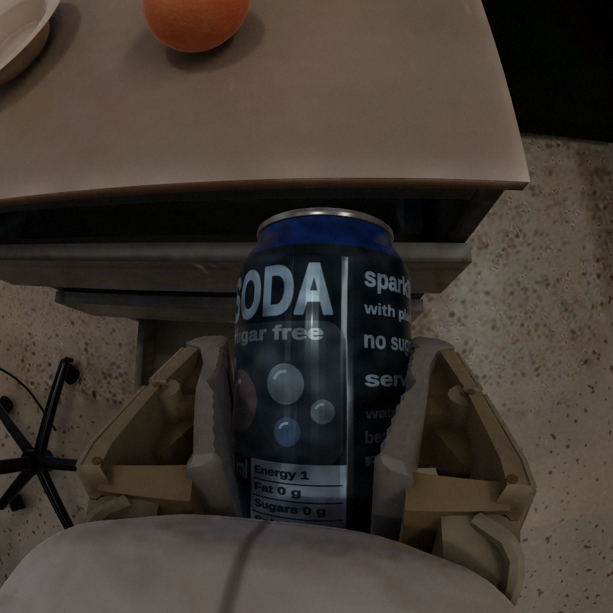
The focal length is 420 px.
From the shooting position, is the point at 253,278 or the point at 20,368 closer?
the point at 253,278

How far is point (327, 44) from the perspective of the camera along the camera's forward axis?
10.49 inches

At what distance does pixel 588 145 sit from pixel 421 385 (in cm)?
143.8

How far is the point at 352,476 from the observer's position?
116mm

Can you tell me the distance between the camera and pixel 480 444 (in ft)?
0.30

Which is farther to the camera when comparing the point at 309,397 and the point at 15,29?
the point at 15,29

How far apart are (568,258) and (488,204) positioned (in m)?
0.96

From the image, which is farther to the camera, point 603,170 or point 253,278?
point 603,170

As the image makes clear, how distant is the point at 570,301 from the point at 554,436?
380 mm

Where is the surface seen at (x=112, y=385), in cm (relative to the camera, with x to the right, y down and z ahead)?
(-54.3, 22.9, 108.0)

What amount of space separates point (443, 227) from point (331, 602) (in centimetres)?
36.8

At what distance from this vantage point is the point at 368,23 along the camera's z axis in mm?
269

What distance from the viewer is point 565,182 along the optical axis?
3.517ft

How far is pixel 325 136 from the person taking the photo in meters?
0.25

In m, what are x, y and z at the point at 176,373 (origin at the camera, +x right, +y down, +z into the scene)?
(-0.042, 0.022, 0.129)

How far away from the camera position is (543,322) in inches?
39.53

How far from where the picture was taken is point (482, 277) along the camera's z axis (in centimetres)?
104.5
